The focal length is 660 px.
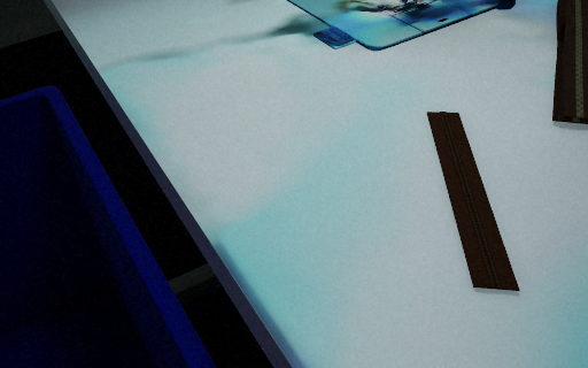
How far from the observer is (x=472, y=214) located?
1.442ft

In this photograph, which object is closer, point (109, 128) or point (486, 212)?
point (486, 212)

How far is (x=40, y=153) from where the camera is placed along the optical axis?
863mm

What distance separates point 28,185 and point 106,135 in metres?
1.24

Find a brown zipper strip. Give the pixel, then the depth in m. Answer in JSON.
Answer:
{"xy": [561, 29], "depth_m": 0.637}

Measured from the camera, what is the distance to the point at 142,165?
1.92 meters

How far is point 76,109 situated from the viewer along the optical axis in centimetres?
223.9

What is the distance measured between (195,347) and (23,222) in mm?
525

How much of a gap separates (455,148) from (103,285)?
0.68 metres

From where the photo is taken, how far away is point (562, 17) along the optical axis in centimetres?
65.6

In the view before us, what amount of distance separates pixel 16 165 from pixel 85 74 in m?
1.70

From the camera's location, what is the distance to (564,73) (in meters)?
0.56

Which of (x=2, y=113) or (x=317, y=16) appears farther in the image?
(x=2, y=113)

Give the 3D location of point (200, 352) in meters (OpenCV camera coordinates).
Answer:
(-0.066, 0.118, 0.465)

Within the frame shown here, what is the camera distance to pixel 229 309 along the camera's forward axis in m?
1.42

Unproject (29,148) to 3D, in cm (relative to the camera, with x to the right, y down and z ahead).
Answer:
(-34.1, -4.5, 85.2)

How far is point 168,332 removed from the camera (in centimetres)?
48.7

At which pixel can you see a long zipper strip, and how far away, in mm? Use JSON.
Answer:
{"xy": [579, 119], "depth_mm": 507}

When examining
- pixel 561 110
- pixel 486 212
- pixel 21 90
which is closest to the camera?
pixel 486 212
